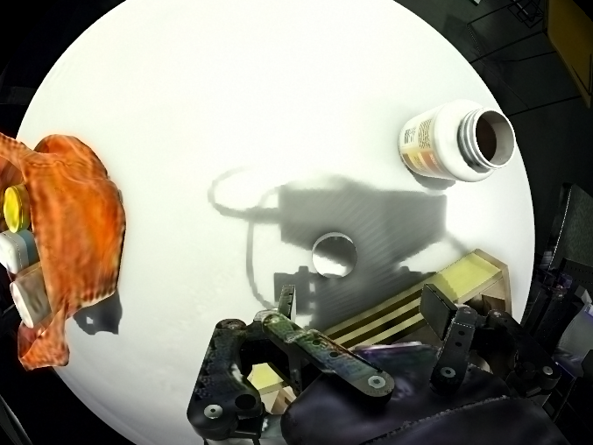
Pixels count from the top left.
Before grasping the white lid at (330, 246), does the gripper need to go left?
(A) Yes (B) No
A

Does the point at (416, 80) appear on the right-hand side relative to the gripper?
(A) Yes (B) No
A

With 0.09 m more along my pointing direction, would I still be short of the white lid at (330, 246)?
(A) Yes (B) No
B

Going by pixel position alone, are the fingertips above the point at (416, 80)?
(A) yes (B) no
B

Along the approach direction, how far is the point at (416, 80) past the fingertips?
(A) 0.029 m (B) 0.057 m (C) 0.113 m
B

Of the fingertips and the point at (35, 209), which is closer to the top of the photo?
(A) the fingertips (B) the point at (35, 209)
B

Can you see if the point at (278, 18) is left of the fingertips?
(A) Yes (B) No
A

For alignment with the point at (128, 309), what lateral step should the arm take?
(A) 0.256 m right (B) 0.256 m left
B

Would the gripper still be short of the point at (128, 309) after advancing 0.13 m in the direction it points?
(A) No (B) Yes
A

